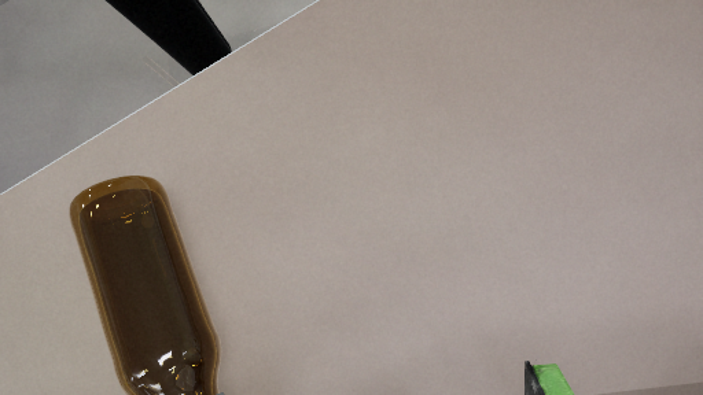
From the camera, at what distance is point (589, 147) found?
0.290 metres

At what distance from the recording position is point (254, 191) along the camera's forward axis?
0.317 m

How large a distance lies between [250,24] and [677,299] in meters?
1.254

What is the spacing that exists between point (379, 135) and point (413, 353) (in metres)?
0.125

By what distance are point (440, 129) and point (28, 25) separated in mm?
1553

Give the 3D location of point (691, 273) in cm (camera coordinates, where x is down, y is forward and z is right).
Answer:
(3.9, 26.8, 17.3)

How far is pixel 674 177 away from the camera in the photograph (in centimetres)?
27.9

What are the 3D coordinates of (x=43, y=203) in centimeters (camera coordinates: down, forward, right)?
(0.4, 34.0, -19.9)

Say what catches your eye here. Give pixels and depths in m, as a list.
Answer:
- brown bottle (175,351): 0.255 m

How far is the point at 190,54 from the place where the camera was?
1011 mm

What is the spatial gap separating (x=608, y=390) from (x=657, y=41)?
0.192 meters

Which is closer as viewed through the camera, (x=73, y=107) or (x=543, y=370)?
(x=543, y=370)

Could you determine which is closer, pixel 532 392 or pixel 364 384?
pixel 532 392

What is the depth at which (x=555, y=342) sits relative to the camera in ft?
0.894

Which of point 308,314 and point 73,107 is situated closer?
point 308,314

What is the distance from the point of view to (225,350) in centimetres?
30.0

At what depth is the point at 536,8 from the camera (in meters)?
0.312

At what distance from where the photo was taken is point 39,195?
1.121ft
